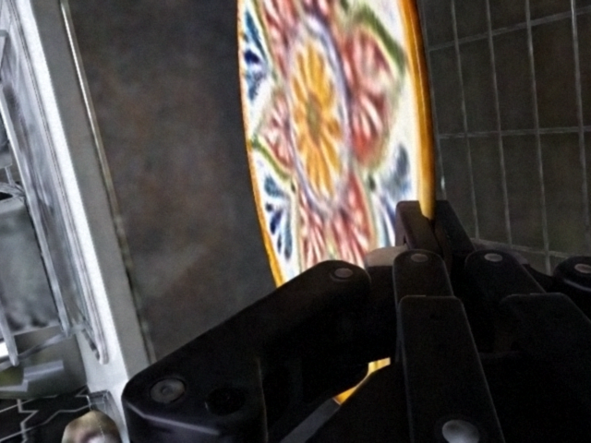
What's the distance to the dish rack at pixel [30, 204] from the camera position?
roughly 560 millimeters
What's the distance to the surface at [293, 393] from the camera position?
roughly 110 millimeters
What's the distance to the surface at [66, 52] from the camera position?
roughly 408 millimeters
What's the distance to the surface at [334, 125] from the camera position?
roughly 256 millimeters
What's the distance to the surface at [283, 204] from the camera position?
roughly 367 millimeters
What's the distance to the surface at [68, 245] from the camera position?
roughly 565 millimeters
